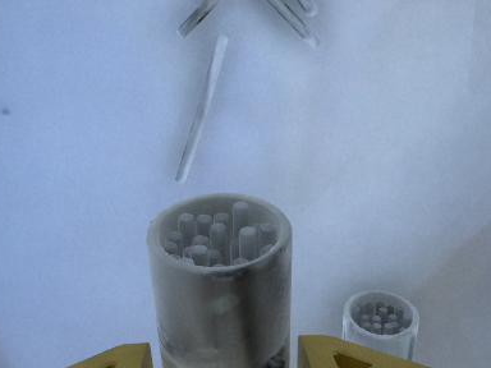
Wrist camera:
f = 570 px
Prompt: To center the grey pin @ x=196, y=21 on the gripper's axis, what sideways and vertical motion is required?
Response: 0.5 centimetres to the left, then 4.2 centimetres up

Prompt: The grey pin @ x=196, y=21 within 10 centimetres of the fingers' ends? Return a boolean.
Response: true

